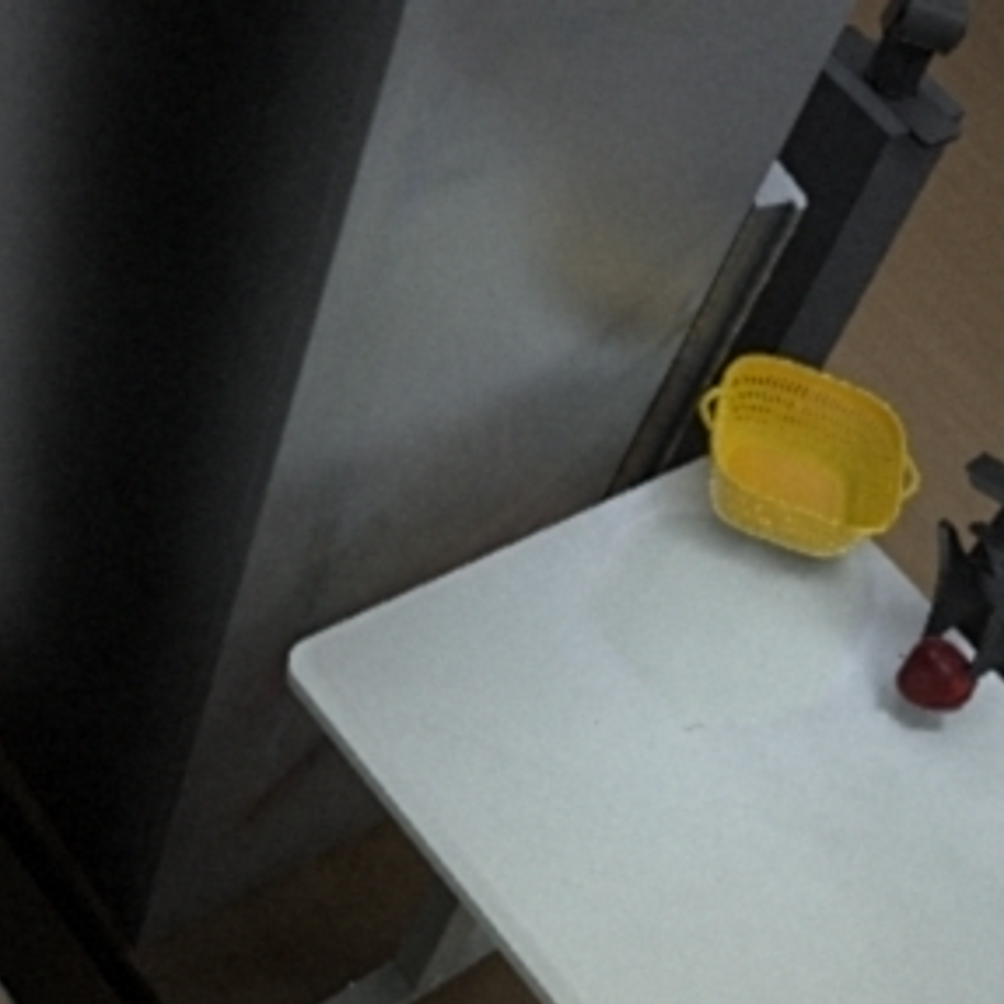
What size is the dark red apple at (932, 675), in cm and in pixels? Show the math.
Actual size ≈ 7.0 cm
Edges: (910, 652), (963, 706)
Apparent size = √((963 − 910)² + (706 − 652)²) = 76 px
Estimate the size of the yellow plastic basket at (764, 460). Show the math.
Actual size ≈ 21.0 cm
Edges: (703, 422), (905, 498)
Apparent size = √((905 − 703)² + (498 − 422)²) = 216 px
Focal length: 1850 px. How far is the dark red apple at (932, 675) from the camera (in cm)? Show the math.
Depth = focal length × actual size ÷ apparent size = 1850 × 7.0 ÷ 76 = 170.4 cm
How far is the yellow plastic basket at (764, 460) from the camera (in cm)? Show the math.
Depth = focal length × actual size ÷ apparent size = 1850 × 21.0 ÷ 216 = 179.9 cm
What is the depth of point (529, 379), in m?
1.63
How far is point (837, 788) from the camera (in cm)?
166.5
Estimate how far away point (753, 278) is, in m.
1.75
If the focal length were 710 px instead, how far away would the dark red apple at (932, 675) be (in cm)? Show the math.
Depth = focal length × actual size ÷ apparent size = 710 × 7.0 ÷ 76 = 65.4 cm
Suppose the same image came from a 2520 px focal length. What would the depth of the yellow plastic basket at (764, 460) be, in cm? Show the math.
Depth = focal length × actual size ÷ apparent size = 2520 × 21.0 ÷ 216 = 245.0 cm
